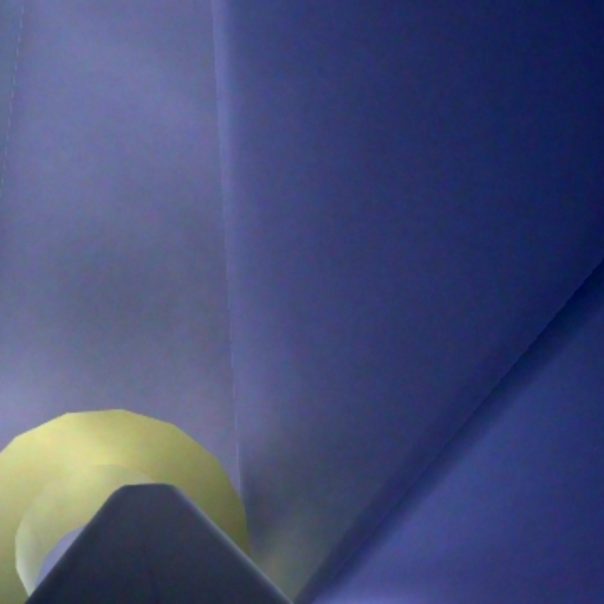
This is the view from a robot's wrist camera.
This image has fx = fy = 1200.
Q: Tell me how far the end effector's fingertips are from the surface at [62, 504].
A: 2.2 centimeters
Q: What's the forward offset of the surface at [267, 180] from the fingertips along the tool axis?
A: 1.3 centimeters
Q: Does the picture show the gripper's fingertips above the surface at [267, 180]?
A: no
